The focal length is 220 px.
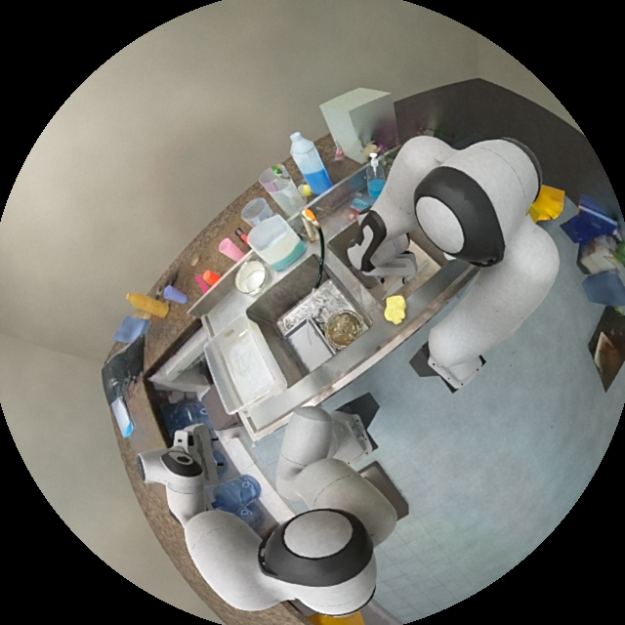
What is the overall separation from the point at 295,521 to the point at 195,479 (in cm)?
32.9

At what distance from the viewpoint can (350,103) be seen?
2.460 ft

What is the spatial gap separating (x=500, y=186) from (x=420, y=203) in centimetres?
8.9

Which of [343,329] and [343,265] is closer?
[343,265]

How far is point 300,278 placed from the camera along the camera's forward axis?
44.65 inches

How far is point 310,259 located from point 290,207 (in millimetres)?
285

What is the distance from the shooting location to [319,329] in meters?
1.218

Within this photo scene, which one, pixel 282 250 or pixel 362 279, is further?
pixel 362 279

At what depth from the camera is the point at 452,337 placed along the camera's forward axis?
0.369 meters

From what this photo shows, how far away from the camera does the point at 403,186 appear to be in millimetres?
269

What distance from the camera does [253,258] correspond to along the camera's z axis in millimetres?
1069

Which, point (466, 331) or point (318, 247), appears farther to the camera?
point (318, 247)

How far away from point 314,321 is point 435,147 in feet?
3.544

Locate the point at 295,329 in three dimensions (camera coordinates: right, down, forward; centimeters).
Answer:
(-9.6, 9.6, 125.0)

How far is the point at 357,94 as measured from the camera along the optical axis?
768mm

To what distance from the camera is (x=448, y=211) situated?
162 mm

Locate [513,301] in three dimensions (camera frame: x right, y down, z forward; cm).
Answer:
(25.1, -1.4, 20.1)
